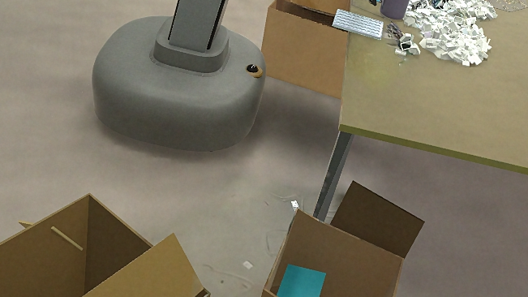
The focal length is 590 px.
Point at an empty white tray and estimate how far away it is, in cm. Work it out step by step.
Position in the image: (352, 22)
Edge pixels: (334, 17), (381, 31)
Apparent size = √((381 - 334)² + (31 - 17)²) = 49 px
True size ≈ 12.9 cm
Distance from the camera = focal length · true size / apparent size = 590 · 12.9 / 49 = 155.3 cm
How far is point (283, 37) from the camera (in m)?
2.411
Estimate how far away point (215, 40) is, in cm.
201.6
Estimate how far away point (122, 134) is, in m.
1.934
